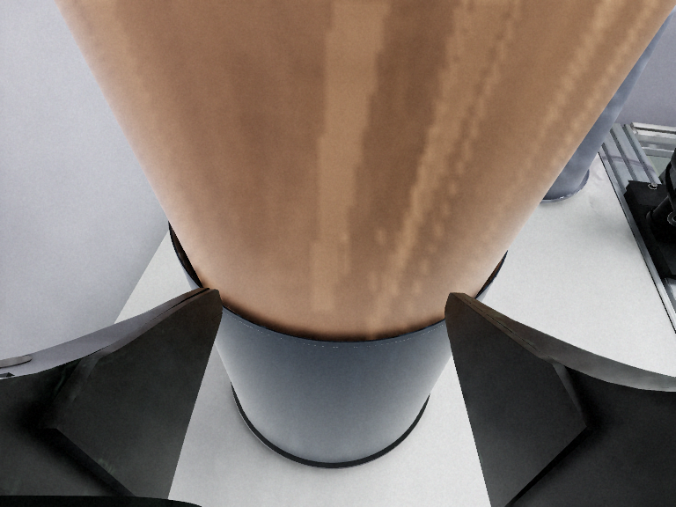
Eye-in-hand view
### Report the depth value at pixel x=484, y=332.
11.5 centimetres

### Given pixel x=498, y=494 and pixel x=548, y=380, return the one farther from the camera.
Pixel x=498, y=494

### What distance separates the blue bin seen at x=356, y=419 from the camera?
28.7 centimetres

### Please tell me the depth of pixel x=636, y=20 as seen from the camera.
9.4 centimetres

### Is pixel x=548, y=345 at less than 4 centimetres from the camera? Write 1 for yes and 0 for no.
0

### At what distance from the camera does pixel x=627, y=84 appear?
52.2 centimetres

